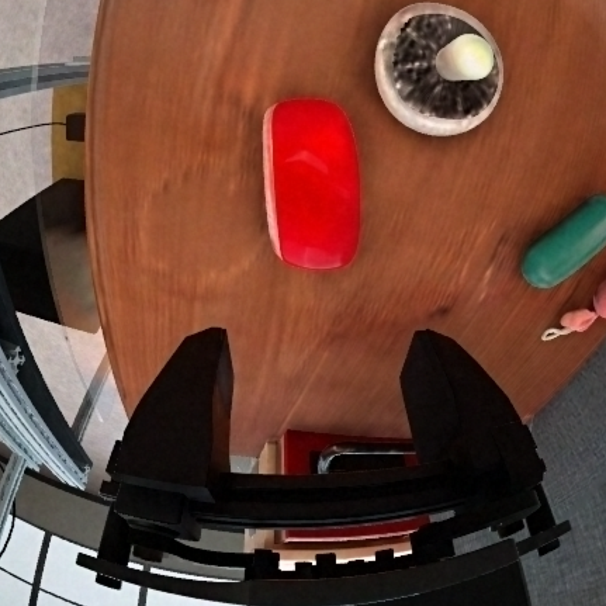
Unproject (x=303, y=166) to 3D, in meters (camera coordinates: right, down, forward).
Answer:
(0.000, -0.040, 0.087)

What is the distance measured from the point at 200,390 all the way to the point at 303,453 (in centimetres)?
19.0

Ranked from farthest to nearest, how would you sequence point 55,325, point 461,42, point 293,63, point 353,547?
point 55,325 → point 353,547 → point 293,63 → point 461,42

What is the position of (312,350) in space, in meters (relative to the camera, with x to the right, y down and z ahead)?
(0.006, 0.027, 0.181)

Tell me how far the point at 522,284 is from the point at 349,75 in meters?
0.148

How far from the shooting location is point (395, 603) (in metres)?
0.018

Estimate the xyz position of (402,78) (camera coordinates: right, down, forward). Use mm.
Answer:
(32, -69, 79)

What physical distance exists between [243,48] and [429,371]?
11.8 centimetres

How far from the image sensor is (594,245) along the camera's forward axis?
0.369 feet

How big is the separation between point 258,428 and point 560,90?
28.9 cm

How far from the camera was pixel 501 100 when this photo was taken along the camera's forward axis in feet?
0.312

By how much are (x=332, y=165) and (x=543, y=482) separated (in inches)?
14.59

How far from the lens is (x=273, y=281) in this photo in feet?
0.489

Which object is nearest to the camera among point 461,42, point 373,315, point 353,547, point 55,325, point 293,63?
point 461,42

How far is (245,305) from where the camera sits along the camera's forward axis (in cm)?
15.8

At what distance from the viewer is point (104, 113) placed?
3.66 inches

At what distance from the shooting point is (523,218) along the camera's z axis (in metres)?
0.130

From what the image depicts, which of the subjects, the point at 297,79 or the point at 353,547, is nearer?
the point at 297,79

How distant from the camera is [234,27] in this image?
7.9 cm

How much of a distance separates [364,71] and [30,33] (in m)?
1.065

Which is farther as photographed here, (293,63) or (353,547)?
(353,547)

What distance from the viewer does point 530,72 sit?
85 mm
